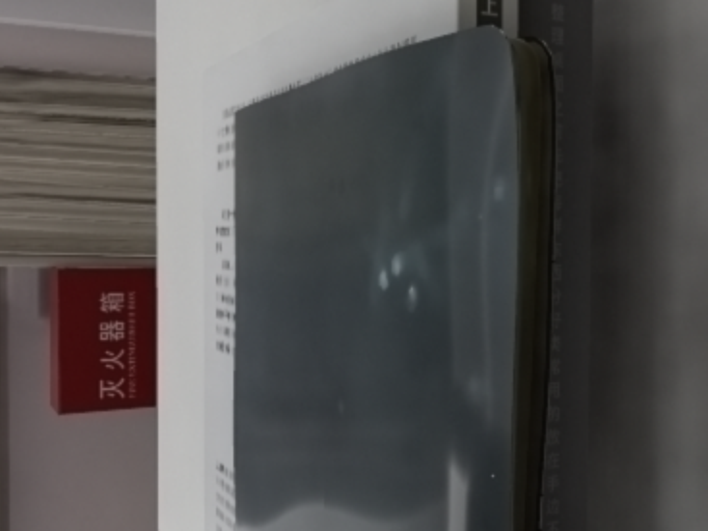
Q1. camera to the thin book @ (388, 180) distance pls
Use millimeters.
A1. 183 millimetres.

Q2. Compute the depth of the spot at pixel (245, 489) in camera coordinates. Use millimeters.
A2. 273 millimetres.

Q3. Give me the range from the camera to the spot at pixel (394, 367). Use millimeters.
A3. 183 millimetres.

Q4. Please tell me the depth of the spot at pixel (552, 186) as seen from the camera. Use millimeters.
A4. 159 millimetres.

Q5. How far would I have to move to get from the thin book @ (388, 180) to the spot at pixel (394, 506) in a straight line, in millimeters?
A5. 62 millimetres.

Q6. please estimate depth for the spot at pixel (53, 29)
Use millimeters.
A6. 1812 millimetres.

